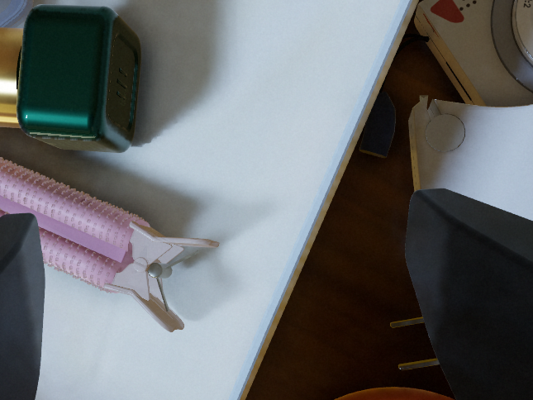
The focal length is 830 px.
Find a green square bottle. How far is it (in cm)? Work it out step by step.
Location: (100, 102)
Endpoints: (72, 149), (85, 5)
Apparent size = √((85 - 72)² + (149 - 5)²) = 145 px
Physical size ≈ 4.3 cm
Distance from the camera = focal length × physical size / apparent size = 830 × 4.3 / 145 = 24.6 cm
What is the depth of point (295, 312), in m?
0.264
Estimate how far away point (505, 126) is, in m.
0.210
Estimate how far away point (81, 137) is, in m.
0.240
